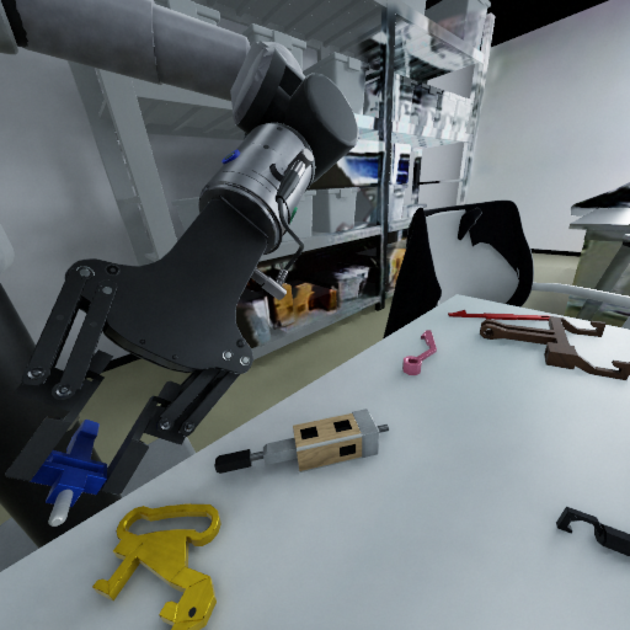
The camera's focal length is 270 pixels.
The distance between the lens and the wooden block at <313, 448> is 22.0 cm.
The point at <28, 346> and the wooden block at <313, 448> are 48.4 cm apart.
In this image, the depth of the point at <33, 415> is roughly 41.0 cm.
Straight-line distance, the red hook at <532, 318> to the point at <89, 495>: 84.4 cm.
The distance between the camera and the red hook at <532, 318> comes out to 44.3 cm.
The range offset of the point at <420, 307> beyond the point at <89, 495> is 30.7 cm.
